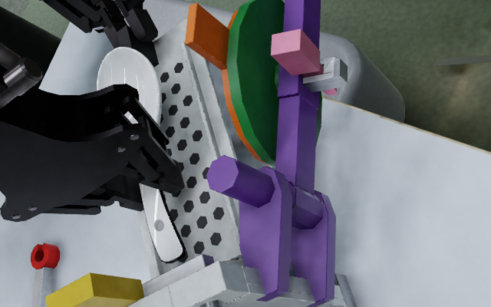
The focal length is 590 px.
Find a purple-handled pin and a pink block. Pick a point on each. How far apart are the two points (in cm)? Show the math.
Purple-handled pin: at (251, 191), depth ≈ 24.6 cm
Pink block: at (293, 47), depth ≈ 26.9 cm
Gap across the image ≈ 6.7 cm
Depth gap = 26.9 − 24.6 = 2.3 cm
Distance = √(gap across the image² + depth gap²) = √(6.7² + 2.3²) = 7.1 cm
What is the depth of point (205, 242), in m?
0.329
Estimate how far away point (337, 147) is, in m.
0.367
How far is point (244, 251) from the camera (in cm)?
26.0
